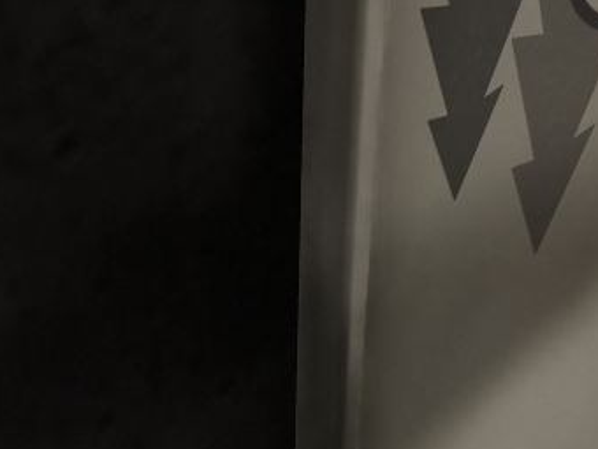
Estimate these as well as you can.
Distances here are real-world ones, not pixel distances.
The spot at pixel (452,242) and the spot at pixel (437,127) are 2.0 cm apart.
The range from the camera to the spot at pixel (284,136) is 15.6 cm.
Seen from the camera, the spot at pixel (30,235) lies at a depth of 13.3 cm.
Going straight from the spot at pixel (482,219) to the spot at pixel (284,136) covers 2.9 cm.
